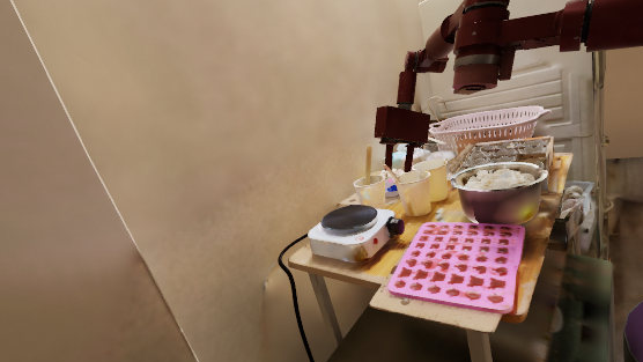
Operator: Depth-wise, how much farther is the steel bowl at (522, 209) than the beige board at (480, 325)? Answer in mm.
Robot: 174
Operator: At what distance from the camera does the whitish cup at (415, 187) appear? Answer in mm.
Robot: 686
Operator: Is the white hot plate at (348, 233) more than 400 mm from where the picture was taken?
Robot: yes
